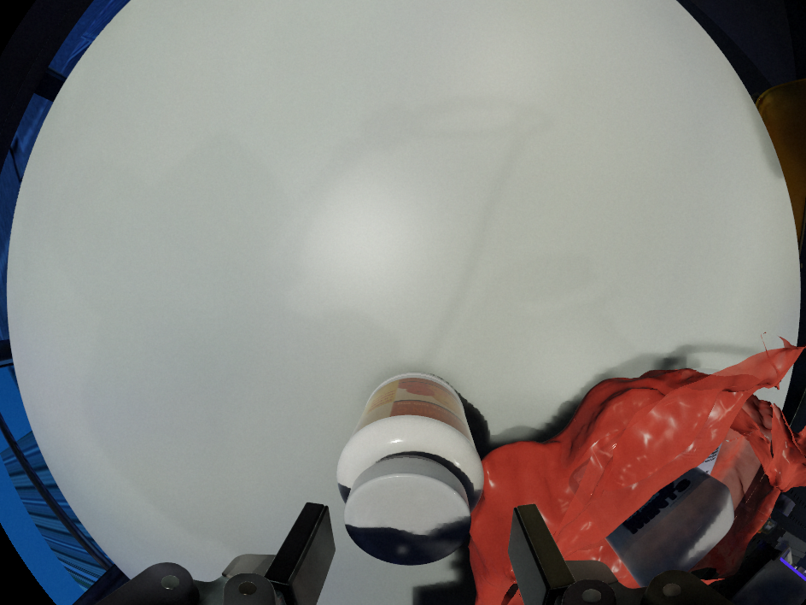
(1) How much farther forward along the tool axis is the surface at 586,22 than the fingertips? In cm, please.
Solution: around 8.7 cm
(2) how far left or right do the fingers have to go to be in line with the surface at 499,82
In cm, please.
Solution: 4.7 cm to the right
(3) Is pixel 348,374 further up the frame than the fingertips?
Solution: yes
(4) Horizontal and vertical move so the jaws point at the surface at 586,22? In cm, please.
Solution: 12.4 cm to the right and 28.5 cm up
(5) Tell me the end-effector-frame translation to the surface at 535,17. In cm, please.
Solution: 8.1 cm to the right, 27.8 cm up and 8.6 cm forward
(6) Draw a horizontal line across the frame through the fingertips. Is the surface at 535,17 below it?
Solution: no
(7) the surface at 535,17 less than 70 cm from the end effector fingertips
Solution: yes
